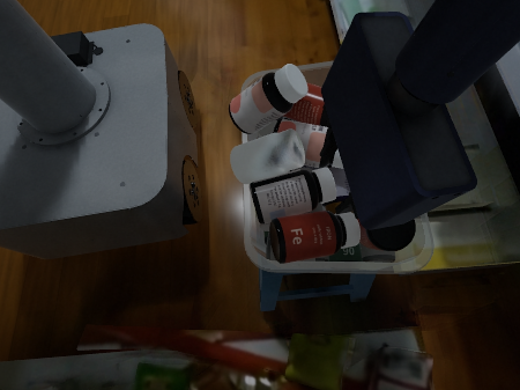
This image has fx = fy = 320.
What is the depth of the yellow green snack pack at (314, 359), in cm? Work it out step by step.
Real span ≈ 11.6 cm
Edge pixels: (289, 354), (344, 365)
Apparent span = sqrt((344 - 289)^2 + (365 - 354)^2) = 56 px
Depth = focal length * real span / apparent span = 320 * 11.6 / 56 = 66.3 cm
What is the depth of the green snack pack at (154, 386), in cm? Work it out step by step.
Real span ≈ 12.2 cm
Edge pixels: (134, 386), (189, 387)
Apparent span = sqrt((189 - 134)^2 + (387 - 386)^2) = 55 px
Depth = focal length * real span / apparent span = 320 * 12.2 / 55 = 71.0 cm
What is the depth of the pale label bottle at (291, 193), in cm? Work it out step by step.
Real span ≈ 8.9 cm
Edge pixels: (254, 204), (320, 186)
Apparent span = sqrt((320 - 254)^2 + (204 - 186)^2) = 68 px
Depth = focal length * real span / apparent span = 320 * 8.9 / 68 = 41.9 cm
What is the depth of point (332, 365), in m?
0.666
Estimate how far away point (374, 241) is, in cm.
38.1
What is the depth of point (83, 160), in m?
0.783
